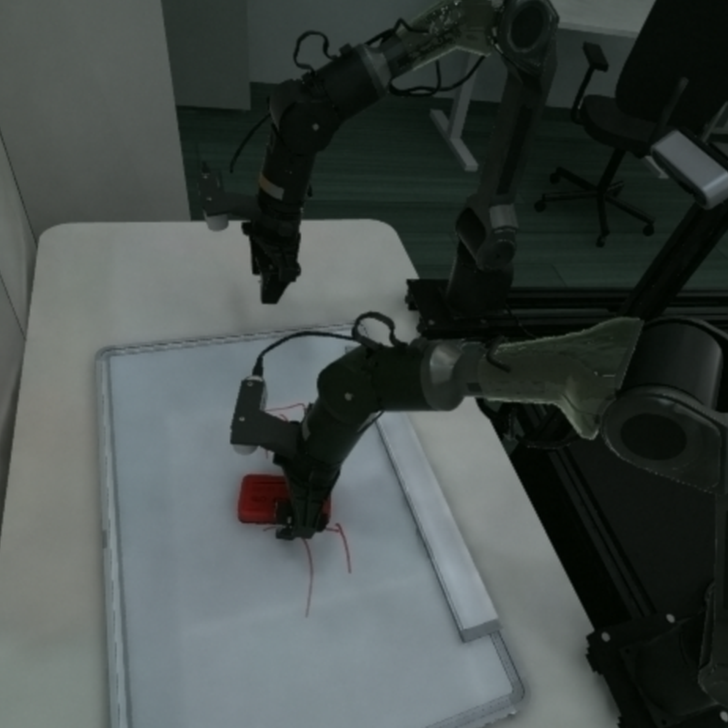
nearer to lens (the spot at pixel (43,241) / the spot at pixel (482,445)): the spot at pixel (482,445)
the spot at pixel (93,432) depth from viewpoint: 28 in
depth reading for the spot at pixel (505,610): 24 in
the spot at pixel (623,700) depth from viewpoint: 20 in
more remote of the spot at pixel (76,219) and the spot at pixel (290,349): the spot at pixel (76,219)
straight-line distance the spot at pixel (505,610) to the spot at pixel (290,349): 19 in
